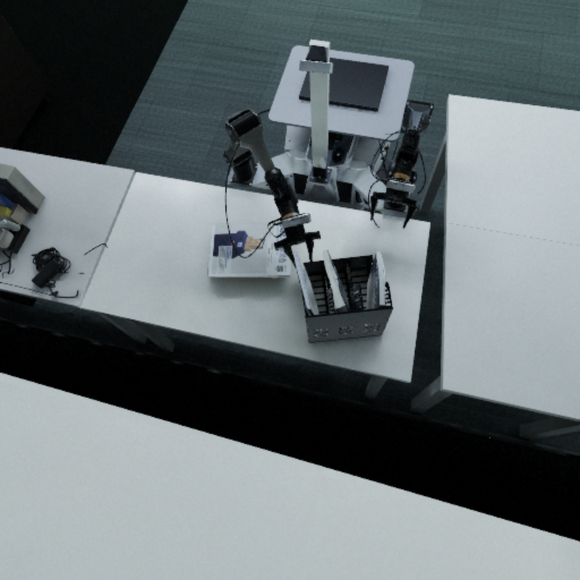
> Need depth of the spot at pixel <486, 438> from the camera.
A) 206 cm B) 941 cm C) 2011 cm D) 440 cm
A) 206 cm
> I want to know how far the power brick @ <44, 273> is from the black book stand @ <382, 314>.
A) 33 cm B) 62 cm C) 17 cm D) 120 cm
D) 120 cm
> what is distance of the black book stand @ <382, 314> to the camera
A) 72 cm B) 130 cm C) 234 cm D) 40 cm
B) 130 cm
